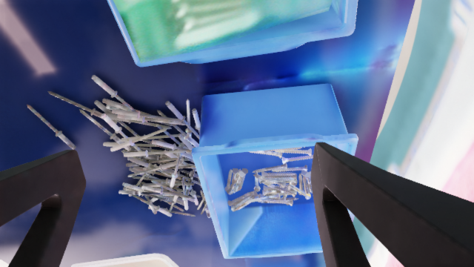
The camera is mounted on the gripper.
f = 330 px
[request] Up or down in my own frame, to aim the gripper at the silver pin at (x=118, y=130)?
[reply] down
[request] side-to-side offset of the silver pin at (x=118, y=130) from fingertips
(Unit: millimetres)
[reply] left by 70 mm
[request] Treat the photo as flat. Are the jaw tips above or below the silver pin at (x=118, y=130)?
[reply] below
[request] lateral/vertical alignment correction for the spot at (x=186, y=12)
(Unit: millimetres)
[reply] left by 7 mm and up by 36 mm
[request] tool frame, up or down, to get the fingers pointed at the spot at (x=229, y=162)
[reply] down
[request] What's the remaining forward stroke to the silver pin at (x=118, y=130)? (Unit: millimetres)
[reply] 114 mm
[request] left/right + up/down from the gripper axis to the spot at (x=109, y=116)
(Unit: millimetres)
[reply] left by 74 mm and down by 44 mm
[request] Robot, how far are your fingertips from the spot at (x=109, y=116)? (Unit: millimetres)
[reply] 143 mm
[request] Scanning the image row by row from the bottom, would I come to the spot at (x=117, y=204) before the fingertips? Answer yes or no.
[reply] yes
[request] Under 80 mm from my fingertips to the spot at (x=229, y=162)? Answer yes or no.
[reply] no
